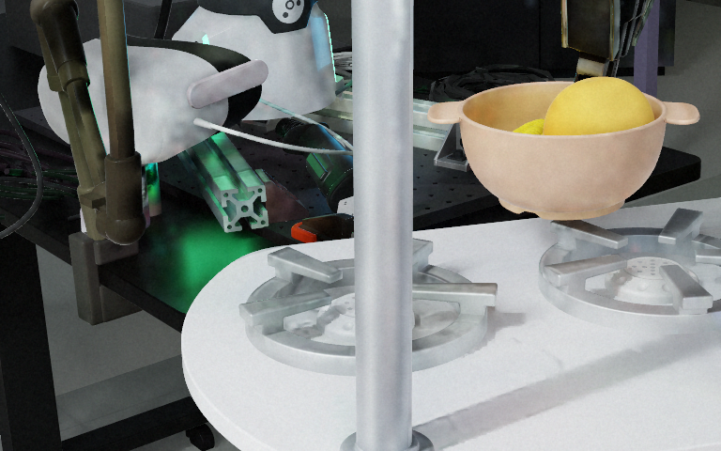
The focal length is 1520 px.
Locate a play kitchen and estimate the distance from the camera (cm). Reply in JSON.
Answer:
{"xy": [383, 279], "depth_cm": 65.1}

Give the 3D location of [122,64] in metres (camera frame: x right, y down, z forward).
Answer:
(-0.169, -0.114, 1.081)

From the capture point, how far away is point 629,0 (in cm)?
89.2

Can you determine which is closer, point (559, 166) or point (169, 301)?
point (559, 166)

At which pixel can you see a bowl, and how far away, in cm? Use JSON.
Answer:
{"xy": [555, 172], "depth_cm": 83.8}

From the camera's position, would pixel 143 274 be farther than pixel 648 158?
Yes

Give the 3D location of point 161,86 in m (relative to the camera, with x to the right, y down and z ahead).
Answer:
(-0.169, -0.118, 1.291)

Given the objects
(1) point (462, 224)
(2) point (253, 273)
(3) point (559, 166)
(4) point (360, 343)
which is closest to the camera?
(4) point (360, 343)

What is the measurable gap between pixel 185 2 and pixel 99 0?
0.759 meters

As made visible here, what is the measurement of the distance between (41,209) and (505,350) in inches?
30.37

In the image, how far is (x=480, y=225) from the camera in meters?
0.968

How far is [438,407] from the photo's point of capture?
738 millimetres

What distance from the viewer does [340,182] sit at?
134.8cm

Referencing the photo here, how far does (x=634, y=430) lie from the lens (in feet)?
2.340

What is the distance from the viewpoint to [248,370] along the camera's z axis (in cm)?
77.8

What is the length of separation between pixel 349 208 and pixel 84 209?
23.2 centimetres

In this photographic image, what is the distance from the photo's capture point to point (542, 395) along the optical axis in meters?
0.749

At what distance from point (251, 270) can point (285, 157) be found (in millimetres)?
650

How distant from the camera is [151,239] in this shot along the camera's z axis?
1.371m
